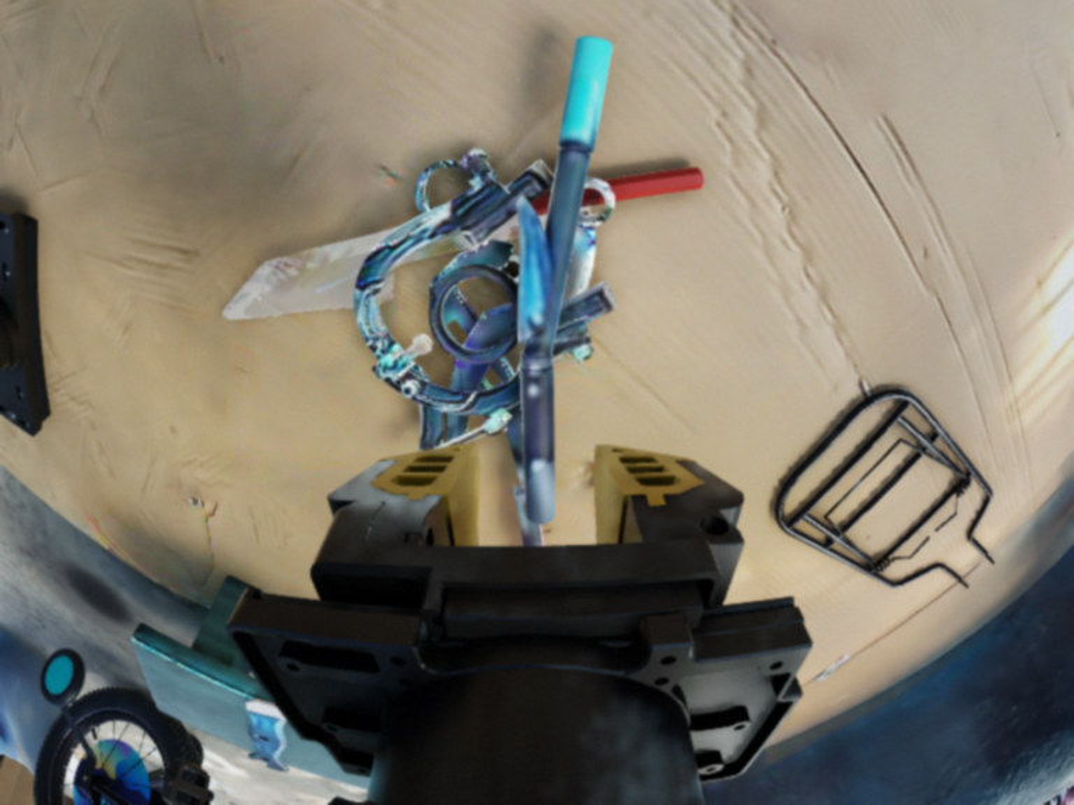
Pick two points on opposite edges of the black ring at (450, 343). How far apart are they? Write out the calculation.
True span ≈ 4.6 cm
Edges: (471, 363), (474, 264)
Span in the image = sqrt((474 - 471)^2 + (363 - 264)^2) = 99 px
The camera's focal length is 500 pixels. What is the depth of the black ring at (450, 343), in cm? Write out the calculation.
Depth = focal length * true span / span in the image = 500 * 4.6 / 99 = 23.2 cm
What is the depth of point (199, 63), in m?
0.178
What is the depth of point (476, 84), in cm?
19.7
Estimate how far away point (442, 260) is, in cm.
24.2
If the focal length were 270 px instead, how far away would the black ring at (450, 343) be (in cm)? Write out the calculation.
Depth = focal length * true span / span in the image = 270 * 4.6 / 99 = 12.5 cm
